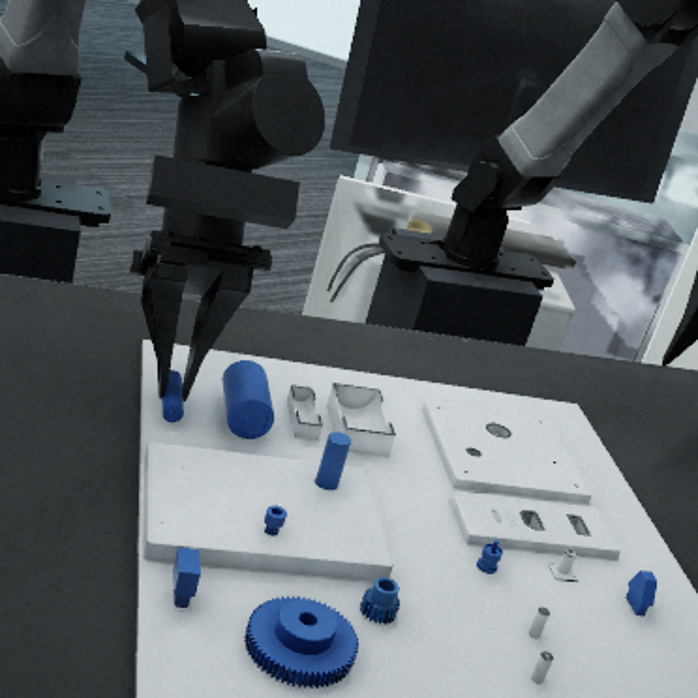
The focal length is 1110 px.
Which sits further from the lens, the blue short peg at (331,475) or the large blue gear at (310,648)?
blue short peg
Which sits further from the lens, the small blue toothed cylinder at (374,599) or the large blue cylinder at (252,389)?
large blue cylinder
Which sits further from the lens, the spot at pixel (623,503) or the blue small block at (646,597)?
spot at pixel (623,503)
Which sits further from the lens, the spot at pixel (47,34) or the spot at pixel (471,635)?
spot at pixel (47,34)
